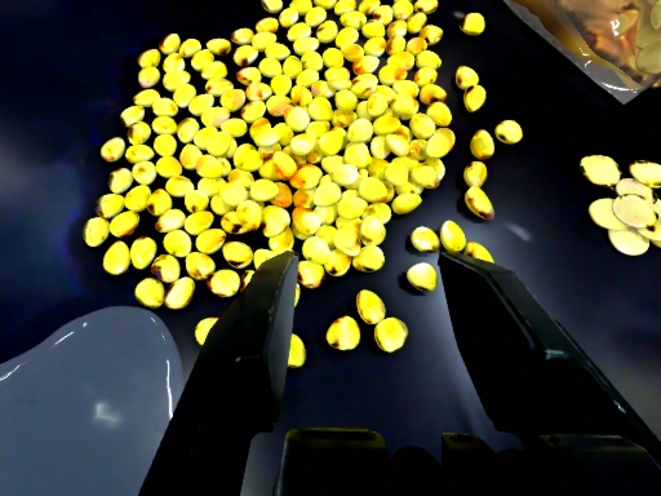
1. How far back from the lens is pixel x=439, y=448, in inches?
approximately 8.5 inches
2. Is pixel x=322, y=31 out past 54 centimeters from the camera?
no
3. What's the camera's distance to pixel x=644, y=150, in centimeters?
approximately 29.7 centimeters
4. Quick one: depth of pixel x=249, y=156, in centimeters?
approximately 28.0 centimeters
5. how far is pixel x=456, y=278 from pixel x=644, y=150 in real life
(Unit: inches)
approximately 13.9 inches
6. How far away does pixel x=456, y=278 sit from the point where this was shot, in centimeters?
approximately 9.3 centimeters
